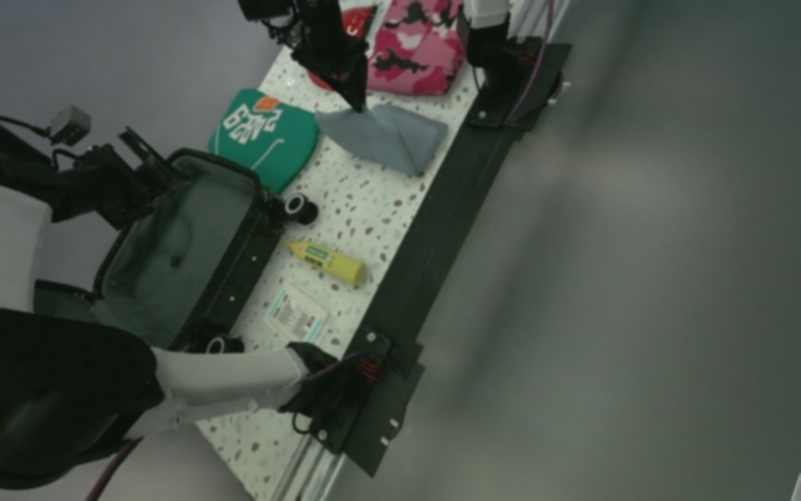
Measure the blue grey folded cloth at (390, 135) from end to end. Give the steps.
Actual size ≈ 24.0 cm
Opposite edges: (315, 110), (435, 151)
Size in the image = sqrt((435 - 315)^2 + (151 - 110)^2) = 127 px
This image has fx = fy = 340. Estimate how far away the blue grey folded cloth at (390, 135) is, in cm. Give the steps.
Depth = focal length * actual size / size in the image = 340 * 24.0 / 127 = 64.3 cm
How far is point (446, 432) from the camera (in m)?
0.479
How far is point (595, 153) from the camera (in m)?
0.517
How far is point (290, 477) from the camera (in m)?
0.569
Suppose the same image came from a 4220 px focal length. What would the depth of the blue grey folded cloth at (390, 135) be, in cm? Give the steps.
Depth = focal length * actual size / size in the image = 4220 * 24.0 / 127 = 797.5 cm
